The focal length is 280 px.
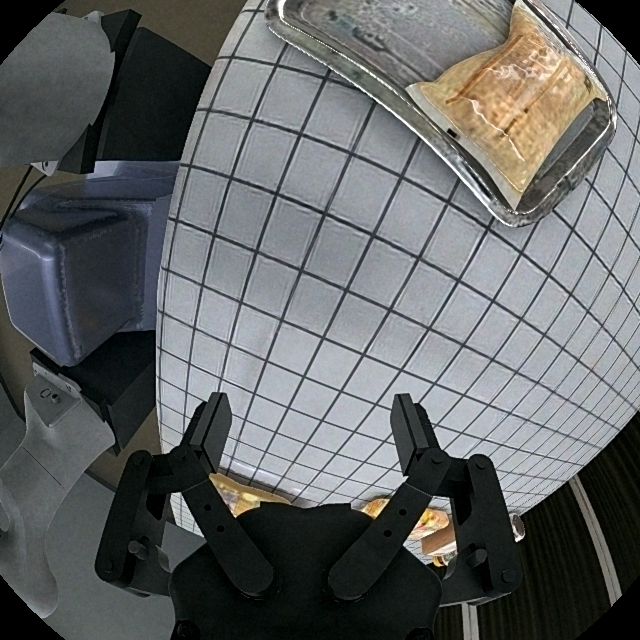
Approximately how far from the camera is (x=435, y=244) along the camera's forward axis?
19.1 cm

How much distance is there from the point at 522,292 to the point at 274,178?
0.22 m

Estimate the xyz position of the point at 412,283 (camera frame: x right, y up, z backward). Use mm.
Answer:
(71, 28, -207)

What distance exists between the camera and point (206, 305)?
0.24m

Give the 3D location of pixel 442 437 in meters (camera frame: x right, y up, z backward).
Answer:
(0.139, -0.134, -0.281)

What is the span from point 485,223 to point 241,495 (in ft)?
1.41

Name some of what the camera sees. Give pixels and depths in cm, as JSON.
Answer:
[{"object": "wrapped bread packet", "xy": [527, 97], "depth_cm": 10.1}]

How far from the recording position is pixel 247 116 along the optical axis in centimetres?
16.2

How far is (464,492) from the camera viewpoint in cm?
9.0

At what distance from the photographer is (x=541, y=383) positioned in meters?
0.23

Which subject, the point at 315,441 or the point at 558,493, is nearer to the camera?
the point at 315,441

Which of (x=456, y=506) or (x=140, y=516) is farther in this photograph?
(x=456, y=506)

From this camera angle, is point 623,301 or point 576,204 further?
point 623,301

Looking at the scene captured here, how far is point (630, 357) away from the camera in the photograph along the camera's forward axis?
0.20 m

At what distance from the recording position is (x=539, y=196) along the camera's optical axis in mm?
147

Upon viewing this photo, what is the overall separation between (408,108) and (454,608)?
4.177 ft

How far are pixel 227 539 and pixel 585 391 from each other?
15.60 inches

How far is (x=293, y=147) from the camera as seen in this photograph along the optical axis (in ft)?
0.56
